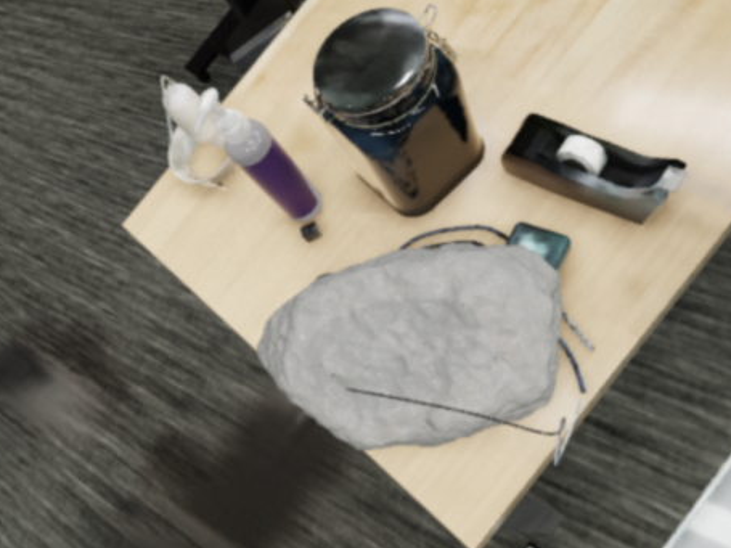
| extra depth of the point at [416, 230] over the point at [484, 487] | 11.3 cm |
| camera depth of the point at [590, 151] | 59.6 cm |
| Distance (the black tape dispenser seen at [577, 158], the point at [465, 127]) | 10.7 cm |
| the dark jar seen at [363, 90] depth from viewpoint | 54.9 cm |
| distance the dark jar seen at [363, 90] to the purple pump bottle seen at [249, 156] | 13.2 cm |
